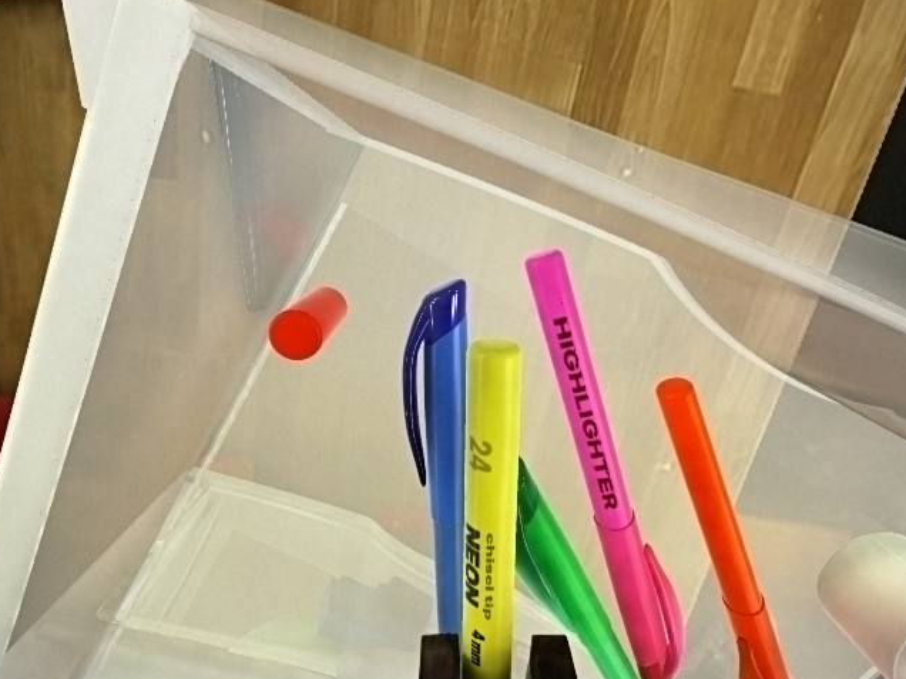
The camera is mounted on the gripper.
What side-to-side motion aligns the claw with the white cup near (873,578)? The TCP must translate sideways to align with the white cup, by 10.8 cm right.
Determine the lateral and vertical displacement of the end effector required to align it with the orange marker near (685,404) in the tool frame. To center the orange marker near (685,404) on the tool axis, the gripper moves 4.9 cm right and 4.6 cm up.
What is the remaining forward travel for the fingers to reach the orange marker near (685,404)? Measured along the approach axis, the fingertips are short of the orange marker near (685,404) by 2.7 cm.
